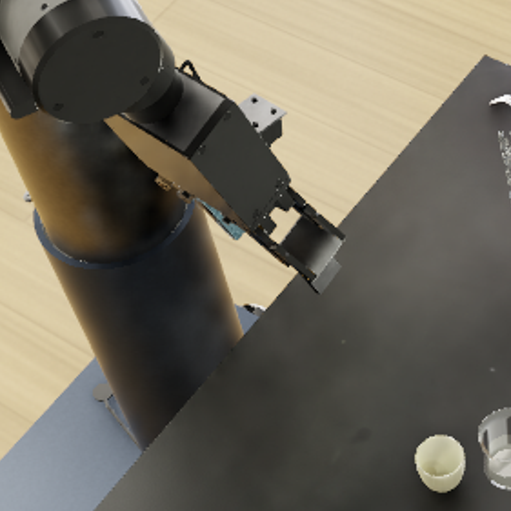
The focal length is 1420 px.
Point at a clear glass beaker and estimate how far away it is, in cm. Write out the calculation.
Location: (500, 446)
Endpoints: (509, 407), (509, 490)
Apparent size = 490 − 407 = 83 px
Real size ≈ 7.4 cm
Depth = focal length × real size / apparent size = 1420 × 7.4 / 83 = 126.6 cm
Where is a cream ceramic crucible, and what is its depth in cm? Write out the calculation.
Location: (435, 460)
Endpoints: (440, 436), (440, 492)
Apparent size = 492 − 436 = 56 px
Real size ≈ 4.9 cm
Depth = focal length × real size / apparent size = 1420 × 4.9 / 56 = 124.3 cm
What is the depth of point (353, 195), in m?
2.431
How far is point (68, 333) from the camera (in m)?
2.340
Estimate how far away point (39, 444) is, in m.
1.892
